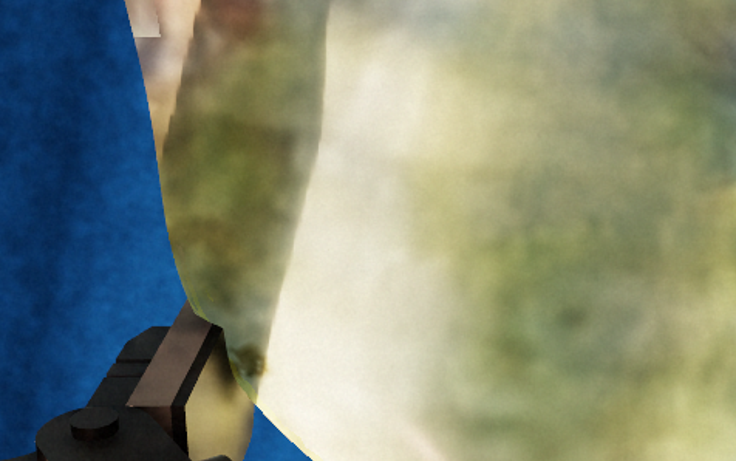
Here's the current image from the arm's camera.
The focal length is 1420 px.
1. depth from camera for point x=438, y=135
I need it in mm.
~160 mm
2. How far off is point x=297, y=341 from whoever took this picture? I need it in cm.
~17.3 cm
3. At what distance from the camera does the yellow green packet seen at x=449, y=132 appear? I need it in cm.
~15.9 cm
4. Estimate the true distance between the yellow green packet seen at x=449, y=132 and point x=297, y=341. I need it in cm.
~3.3 cm
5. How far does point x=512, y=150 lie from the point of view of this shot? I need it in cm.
~15.9 cm
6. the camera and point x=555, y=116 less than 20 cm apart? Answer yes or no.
yes
